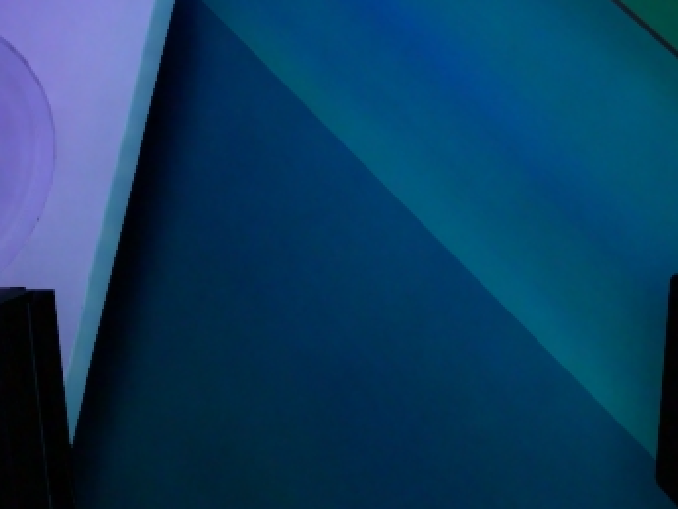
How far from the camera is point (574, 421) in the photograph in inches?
4.35

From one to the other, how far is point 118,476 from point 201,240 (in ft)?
0.141

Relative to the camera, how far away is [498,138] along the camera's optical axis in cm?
12.2

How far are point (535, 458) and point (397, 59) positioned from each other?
0.075m

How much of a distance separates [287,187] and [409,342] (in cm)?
3.6

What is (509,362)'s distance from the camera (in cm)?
11.4

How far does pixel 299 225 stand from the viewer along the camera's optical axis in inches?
4.84

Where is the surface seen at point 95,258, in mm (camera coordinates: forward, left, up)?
(112, 39, -1)

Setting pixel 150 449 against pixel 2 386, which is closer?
pixel 2 386

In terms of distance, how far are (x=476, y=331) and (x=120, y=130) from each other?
6.8 cm

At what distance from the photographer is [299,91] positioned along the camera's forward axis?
128mm

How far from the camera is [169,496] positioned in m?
0.114

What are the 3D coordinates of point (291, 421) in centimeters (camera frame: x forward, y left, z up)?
(11.5, 0.8, -2.8)

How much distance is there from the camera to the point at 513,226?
0.118 metres

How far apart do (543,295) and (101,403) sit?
79 millimetres

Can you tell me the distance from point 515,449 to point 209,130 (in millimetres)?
79

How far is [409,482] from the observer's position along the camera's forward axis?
0.364ft

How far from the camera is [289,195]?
4.89 inches

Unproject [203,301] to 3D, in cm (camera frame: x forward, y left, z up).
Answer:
(12.2, 2.4, -0.8)

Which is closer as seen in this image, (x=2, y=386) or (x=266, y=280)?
(x=2, y=386)

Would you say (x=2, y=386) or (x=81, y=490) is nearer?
(x=2, y=386)
